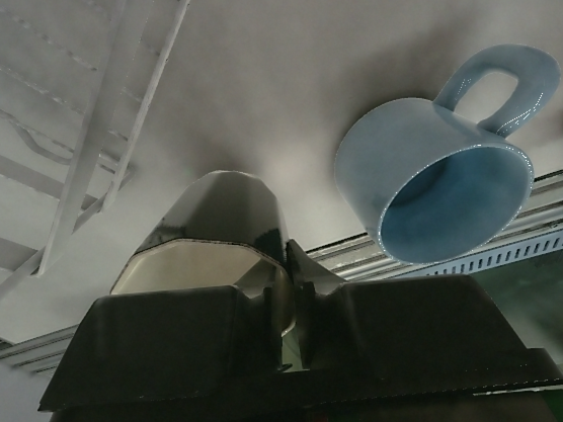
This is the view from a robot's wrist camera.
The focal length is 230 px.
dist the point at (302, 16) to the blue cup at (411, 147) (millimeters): 109
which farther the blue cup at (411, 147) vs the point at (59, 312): point at (59, 312)
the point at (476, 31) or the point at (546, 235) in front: point at (476, 31)
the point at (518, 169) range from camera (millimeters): 131
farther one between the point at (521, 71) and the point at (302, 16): point at (302, 16)
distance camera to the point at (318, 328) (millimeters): 55
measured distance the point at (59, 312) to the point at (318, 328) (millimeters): 414
